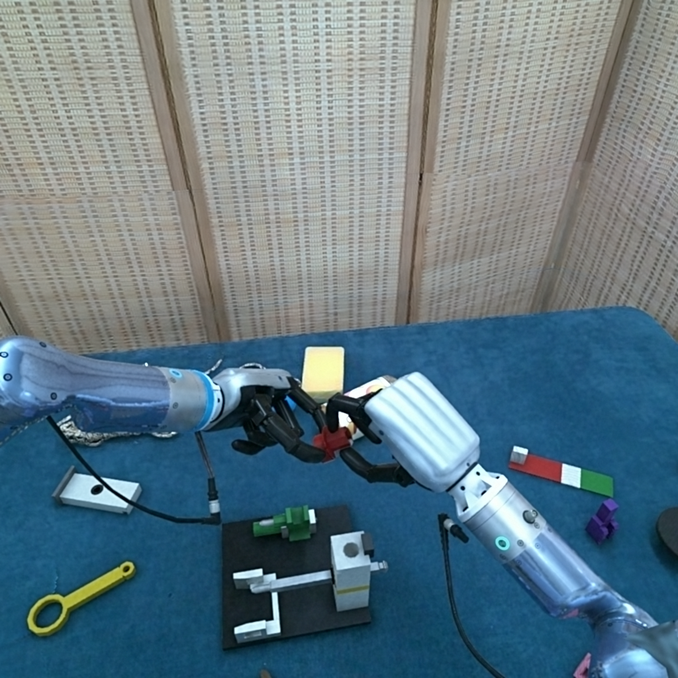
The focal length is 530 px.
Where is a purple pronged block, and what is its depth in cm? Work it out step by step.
Position in the image: (603, 516)
Opposite edges: (595, 514), (616, 530)
Apparent size = sqrt((616 - 595)**2 + (530 - 514)**2) = 26 px
Physical size ~ 3.4 cm
Depth = focal length * physical size / apparent size = 530 * 3.4 / 26 = 69.3 cm
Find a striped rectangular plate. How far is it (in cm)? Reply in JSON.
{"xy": [541, 464], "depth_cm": 81.1}
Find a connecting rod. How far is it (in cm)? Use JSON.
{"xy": [100, 586], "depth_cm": 66.8}
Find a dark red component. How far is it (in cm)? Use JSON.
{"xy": [326, 440], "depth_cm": 54.9}
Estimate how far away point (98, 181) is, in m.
1.089
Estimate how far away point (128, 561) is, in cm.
70.4
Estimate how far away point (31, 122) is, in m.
1.010
